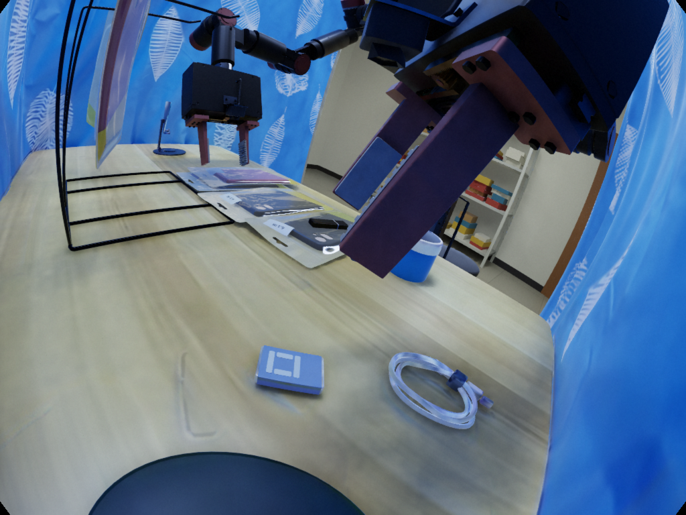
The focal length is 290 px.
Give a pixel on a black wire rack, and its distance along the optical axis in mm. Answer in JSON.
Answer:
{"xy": [57, 129], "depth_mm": 140}

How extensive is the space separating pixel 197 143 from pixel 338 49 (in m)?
0.529

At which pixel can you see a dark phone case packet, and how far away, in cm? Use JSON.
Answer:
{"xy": [258, 202], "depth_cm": 42.2}

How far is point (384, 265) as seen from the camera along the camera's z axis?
9.7 cm

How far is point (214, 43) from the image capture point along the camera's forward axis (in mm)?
380

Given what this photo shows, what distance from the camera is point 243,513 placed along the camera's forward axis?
77mm

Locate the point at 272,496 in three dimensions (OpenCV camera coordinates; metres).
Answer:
(-0.029, 0.097, 0.088)

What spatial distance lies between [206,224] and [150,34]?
2.153ft

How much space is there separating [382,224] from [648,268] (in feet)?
0.581

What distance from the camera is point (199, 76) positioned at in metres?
0.354

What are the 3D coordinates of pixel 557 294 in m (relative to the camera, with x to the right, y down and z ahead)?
(0.490, 0.084, 0.535)

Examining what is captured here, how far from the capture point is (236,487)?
0.283ft

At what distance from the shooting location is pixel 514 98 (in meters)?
0.062

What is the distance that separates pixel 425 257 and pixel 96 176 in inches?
21.13

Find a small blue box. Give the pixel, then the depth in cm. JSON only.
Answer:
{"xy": [299, 377], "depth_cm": 16.5}

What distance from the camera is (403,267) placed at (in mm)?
348

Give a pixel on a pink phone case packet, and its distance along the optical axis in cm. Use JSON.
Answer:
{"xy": [221, 177], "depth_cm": 48.0}

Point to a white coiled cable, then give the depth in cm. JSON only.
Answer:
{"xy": [460, 379], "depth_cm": 19.9}

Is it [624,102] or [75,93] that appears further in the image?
[75,93]

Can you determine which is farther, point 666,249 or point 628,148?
point 628,148

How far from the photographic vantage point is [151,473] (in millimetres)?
76

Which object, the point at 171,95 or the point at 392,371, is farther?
the point at 171,95
